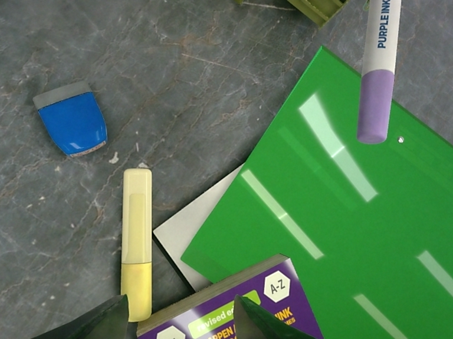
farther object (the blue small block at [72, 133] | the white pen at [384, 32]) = the blue small block
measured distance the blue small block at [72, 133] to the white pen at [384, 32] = 20.1 cm
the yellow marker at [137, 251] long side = 7.5 cm
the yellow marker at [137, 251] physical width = 2.3 cm
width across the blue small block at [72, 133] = 4.2 cm
